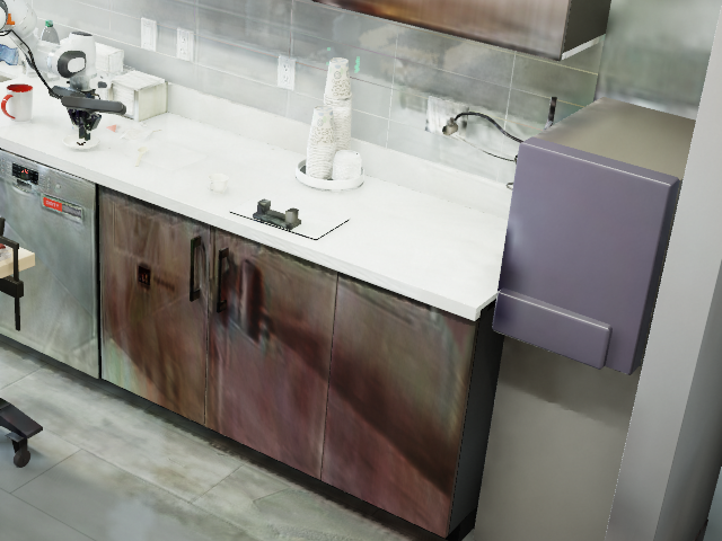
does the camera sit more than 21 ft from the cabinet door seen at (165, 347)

No.

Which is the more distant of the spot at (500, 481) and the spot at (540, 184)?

The spot at (500, 481).

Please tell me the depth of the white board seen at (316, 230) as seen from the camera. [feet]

Approximately 11.4 ft.

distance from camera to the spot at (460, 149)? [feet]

Approximately 12.2 ft.

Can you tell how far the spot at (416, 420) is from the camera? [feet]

Approximately 11.2 ft.

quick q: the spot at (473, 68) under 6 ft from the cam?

No.

